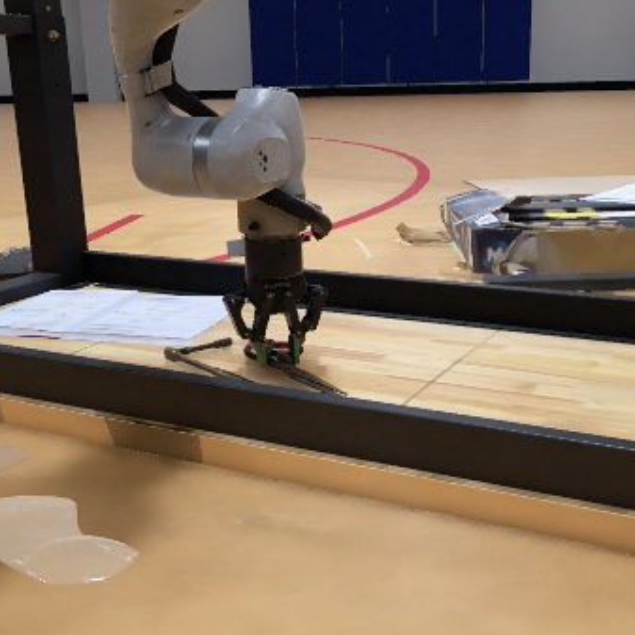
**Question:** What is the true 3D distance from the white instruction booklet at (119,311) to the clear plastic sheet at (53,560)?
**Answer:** 793 mm

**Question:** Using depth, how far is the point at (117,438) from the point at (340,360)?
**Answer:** 338 mm

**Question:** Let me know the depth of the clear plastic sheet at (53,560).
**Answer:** 847 mm

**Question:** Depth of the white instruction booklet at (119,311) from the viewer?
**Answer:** 1601 mm

